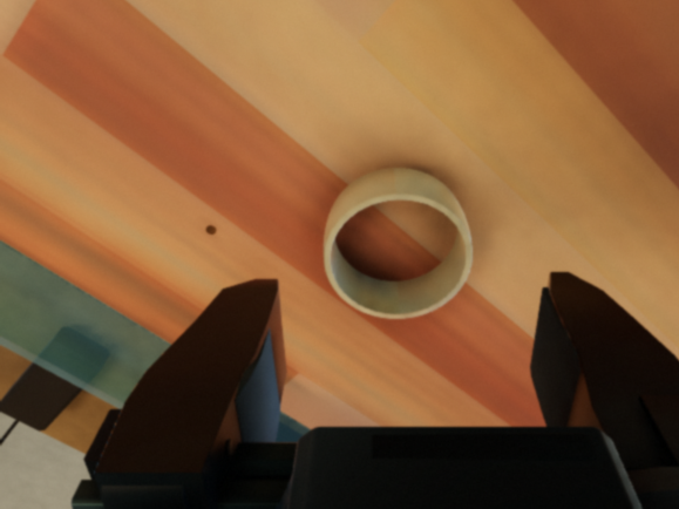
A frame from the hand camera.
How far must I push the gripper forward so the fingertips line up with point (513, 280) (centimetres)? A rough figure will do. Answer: 4
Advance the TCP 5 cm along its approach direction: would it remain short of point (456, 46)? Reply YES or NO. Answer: NO.
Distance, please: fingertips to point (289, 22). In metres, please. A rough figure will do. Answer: 0.07
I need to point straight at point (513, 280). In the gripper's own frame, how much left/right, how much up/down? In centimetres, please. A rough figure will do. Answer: right by 3, down by 2
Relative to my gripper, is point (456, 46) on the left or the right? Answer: right
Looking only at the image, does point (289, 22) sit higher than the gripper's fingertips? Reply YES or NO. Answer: YES.
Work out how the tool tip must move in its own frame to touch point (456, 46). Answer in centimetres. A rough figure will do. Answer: right by 1, up by 5, forward by 4
